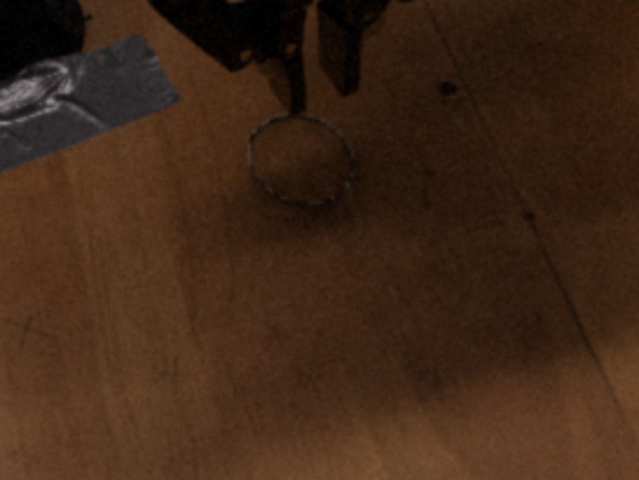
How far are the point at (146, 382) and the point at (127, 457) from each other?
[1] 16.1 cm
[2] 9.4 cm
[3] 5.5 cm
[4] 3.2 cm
[4]
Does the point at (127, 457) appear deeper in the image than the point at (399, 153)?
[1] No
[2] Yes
[1]
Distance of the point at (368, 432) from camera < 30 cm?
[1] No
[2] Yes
[1]
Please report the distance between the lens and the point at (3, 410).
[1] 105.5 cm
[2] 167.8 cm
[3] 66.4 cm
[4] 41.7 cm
[4]
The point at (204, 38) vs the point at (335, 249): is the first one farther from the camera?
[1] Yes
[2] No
[2]
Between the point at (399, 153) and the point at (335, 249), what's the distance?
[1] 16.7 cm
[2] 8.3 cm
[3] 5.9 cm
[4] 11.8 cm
[3]
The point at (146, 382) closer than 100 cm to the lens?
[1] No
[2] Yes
[2]
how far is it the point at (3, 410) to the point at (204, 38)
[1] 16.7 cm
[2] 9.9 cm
[1]
